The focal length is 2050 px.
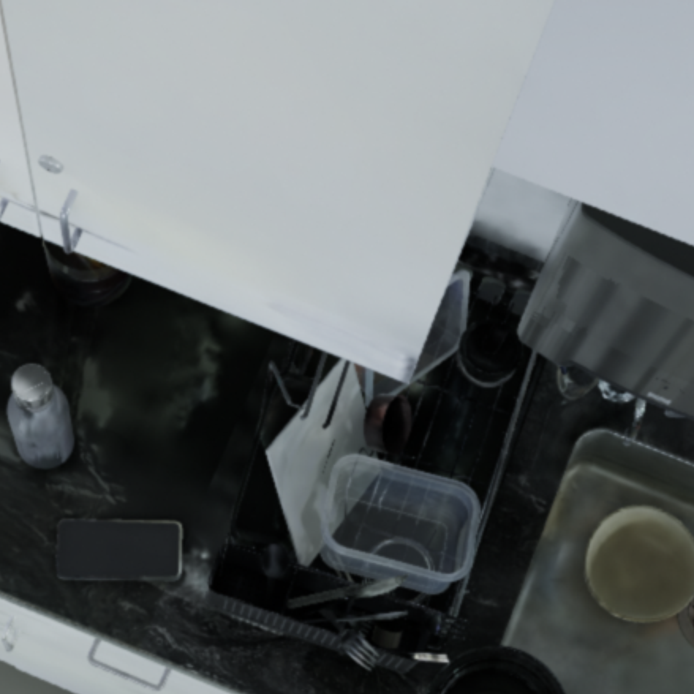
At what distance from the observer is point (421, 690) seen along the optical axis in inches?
96.41

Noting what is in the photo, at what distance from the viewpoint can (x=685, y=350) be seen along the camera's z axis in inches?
80.05

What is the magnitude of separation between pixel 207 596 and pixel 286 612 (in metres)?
0.10

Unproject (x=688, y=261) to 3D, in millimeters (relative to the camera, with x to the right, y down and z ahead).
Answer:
(311, -78, 1881)

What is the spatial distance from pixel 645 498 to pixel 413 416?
1.304 ft

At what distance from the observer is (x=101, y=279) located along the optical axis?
2.46m

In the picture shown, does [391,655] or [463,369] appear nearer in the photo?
[391,655]

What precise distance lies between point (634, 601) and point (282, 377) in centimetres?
63.6

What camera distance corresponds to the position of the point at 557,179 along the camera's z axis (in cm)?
150.9

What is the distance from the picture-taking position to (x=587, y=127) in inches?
55.73

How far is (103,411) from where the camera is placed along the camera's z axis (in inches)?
99.20

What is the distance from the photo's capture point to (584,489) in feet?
8.82

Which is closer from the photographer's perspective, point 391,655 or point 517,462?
point 391,655

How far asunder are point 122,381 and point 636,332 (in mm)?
745

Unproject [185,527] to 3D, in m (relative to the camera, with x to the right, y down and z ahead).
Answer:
(-0.195, 0.219, 2.485)

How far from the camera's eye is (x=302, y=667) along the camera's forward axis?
8.023ft

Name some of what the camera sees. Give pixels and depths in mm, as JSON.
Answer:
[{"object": "bottle", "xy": [35, 416], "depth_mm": 2303}, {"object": "clear plastic container", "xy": [394, 511], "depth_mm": 2407}, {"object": "beige bowl", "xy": [650, 550], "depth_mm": 2662}, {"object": "phone", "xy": [147, 554], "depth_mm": 2458}]

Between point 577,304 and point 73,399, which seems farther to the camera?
point 73,399
